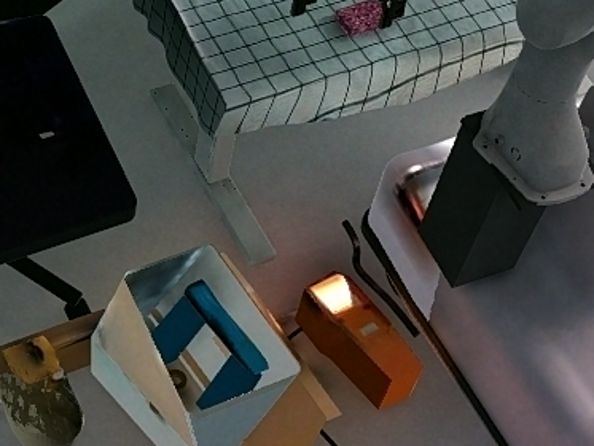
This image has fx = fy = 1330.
camera depth of the white tub at (123, 336):
2.52 m.
farthest of the surface at (226, 164) and the surface at (3, 215):
The surface at (226, 164).
the office chair at (43, 158) distance from lens:
2.43 m.
nearer item, the surface at (352, 104) vs the surface at (327, 287):
The surface at (352, 104).
the office chair at (43, 158)–the white tub at (123, 336) distance:
0.37 m.
the surface at (223, 395) depth value:
2.54 m.
distance the surface at (3, 215) to the surface at (524, 305):
0.99 m.
